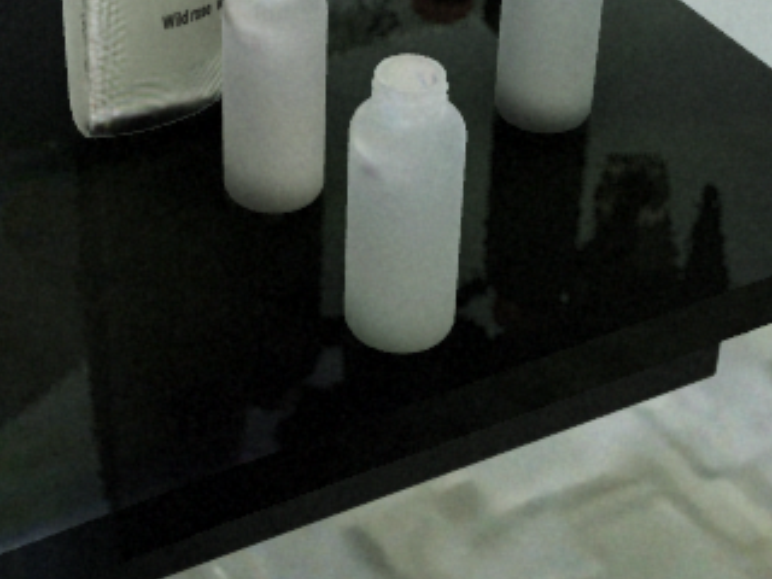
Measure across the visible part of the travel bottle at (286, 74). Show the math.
Actual size ≈ 3.2 cm
Opposite edges: (222, 74), (325, 74)
Size in the image = 325 - 222 = 103 px
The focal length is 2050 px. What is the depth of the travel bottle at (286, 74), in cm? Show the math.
Distance = focal length * actual size / size in the image = 2050 * 3.2 / 103 = 63.7 cm
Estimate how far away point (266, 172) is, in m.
0.65
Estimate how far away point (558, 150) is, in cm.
68.1
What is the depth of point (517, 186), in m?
0.67
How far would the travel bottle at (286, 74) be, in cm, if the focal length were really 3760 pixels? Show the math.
Distance = focal length * actual size / size in the image = 3760 * 3.2 / 103 = 116.8 cm
